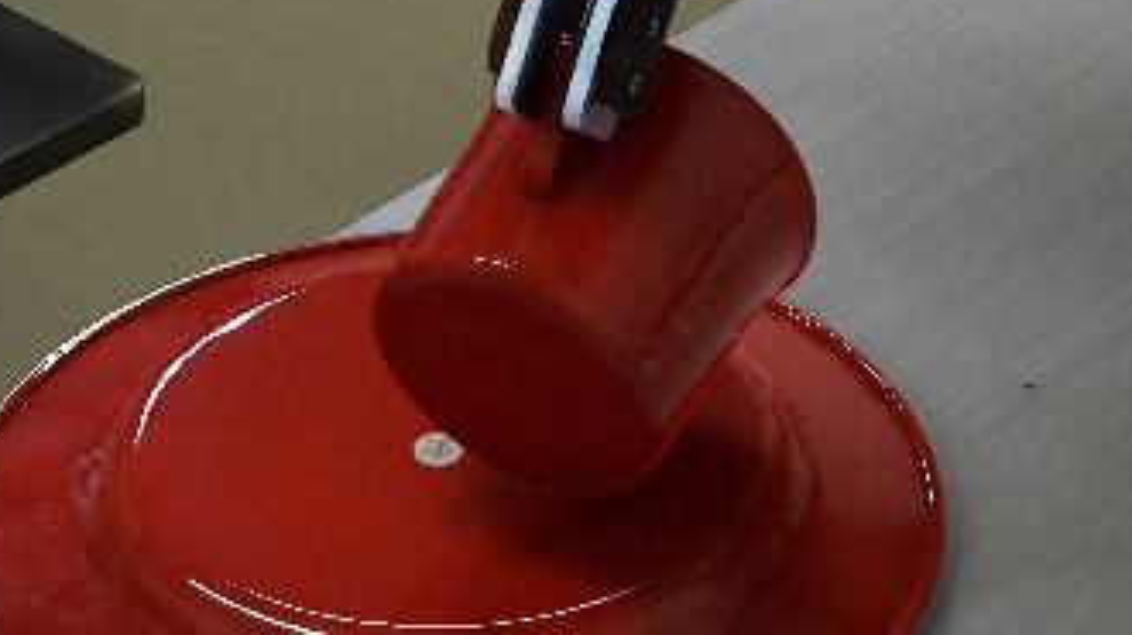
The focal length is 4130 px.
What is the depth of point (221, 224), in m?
2.89
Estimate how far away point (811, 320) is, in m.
1.13
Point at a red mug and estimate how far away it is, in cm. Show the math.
Location: (516, 269)
Endpoints: (449, 436), (724, 75)
Size in the image = √((724 - 449)² + (436 - 75)²) = 454 px
Physical size ≈ 11.2 cm
Depth = focal length × physical size / size in the image = 4130 × 11.2 / 454 = 101.9 cm
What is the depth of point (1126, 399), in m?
1.10
